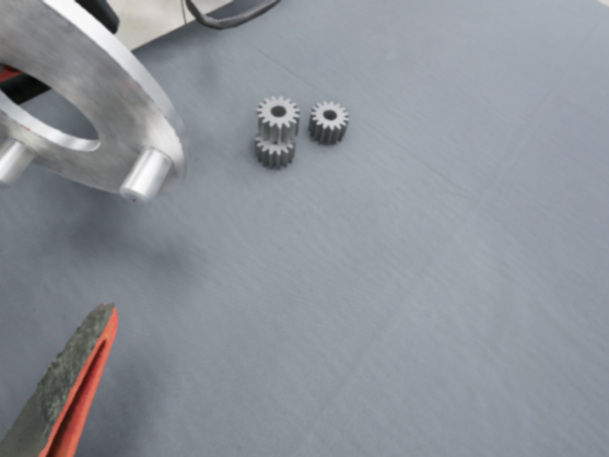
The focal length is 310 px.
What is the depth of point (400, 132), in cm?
37.0
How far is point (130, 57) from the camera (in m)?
0.11
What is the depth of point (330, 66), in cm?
40.9
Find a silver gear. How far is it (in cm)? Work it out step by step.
Pixel: (327, 116)
Opposite edges: (325, 142), (332, 101)
Size in pixels = sqrt((332 - 325)**2 + (142 - 101)**2) = 42 px
Actual size ~ 4.4 cm
Depth = focal length * actual size / size in pixels = 310 * 4.4 / 42 = 32.5 cm
